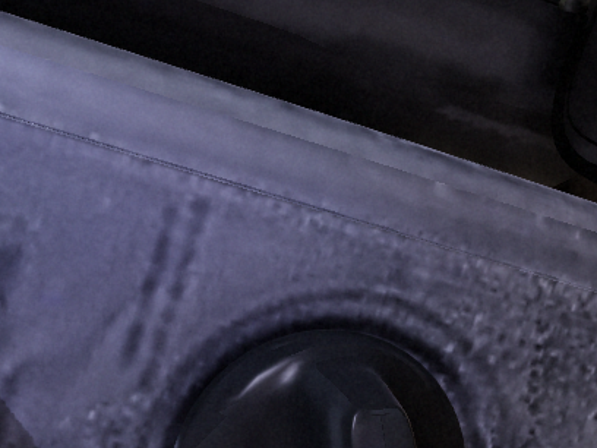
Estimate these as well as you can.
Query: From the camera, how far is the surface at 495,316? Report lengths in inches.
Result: 4.8 in
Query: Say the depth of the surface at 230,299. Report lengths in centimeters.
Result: 11.4 cm
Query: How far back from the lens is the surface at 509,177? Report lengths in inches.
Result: 4.9 in
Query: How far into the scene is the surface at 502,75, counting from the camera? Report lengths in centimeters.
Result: 20.2 cm
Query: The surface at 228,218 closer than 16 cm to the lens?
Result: yes
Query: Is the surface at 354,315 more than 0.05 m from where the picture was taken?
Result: yes
